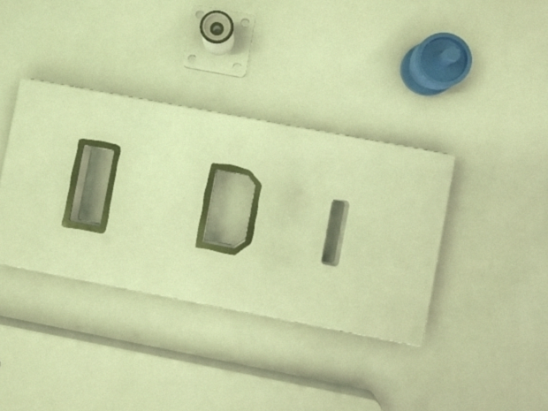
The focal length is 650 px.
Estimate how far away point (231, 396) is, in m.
0.168
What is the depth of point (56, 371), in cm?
17.0
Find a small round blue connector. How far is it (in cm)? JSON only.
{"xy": [437, 59], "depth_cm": 16.2}
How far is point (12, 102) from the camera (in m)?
0.183
